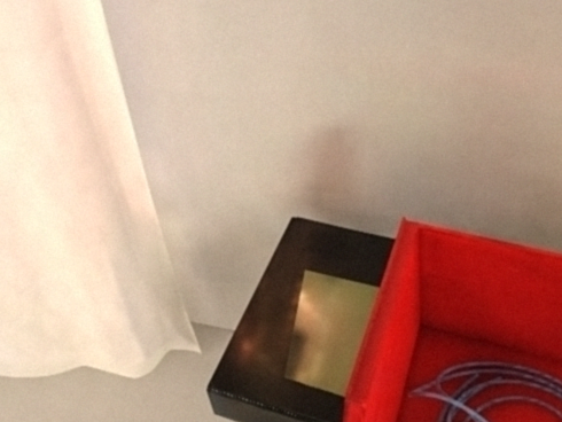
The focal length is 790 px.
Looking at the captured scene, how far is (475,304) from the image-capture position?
67.2cm

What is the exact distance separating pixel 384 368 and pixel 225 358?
0.636ft

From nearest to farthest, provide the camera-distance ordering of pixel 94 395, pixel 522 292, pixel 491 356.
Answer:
1. pixel 522 292
2. pixel 491 356
3. pixel 94 395

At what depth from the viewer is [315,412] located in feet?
2.212

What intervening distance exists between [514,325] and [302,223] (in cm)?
24.4

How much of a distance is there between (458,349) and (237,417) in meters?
0.206

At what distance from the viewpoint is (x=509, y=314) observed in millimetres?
665

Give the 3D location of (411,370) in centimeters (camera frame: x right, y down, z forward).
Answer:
(11.2, 13.8, 68.9)

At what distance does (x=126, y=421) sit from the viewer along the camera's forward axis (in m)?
1.013

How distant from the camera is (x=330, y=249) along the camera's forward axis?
0.795 m

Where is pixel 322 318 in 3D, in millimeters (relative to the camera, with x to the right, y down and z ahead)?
(39, 99, 738)

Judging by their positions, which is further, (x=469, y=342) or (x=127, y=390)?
(x=127, y=390)

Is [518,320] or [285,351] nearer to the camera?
[518,320]

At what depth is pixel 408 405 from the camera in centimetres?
66.7

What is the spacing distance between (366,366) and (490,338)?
19.7 centimetres

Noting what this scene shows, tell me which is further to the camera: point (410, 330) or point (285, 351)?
point (285, 351)

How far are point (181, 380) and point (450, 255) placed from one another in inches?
20.63

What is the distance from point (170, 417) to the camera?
3.323ft

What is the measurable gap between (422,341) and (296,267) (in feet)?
0.478

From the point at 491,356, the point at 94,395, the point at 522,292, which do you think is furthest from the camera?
the point at 94,395

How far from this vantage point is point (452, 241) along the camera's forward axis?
0.629m

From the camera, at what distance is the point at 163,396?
1035 millimetres

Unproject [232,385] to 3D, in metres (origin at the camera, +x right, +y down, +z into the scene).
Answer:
(-0.043, 0.154, 0.700)
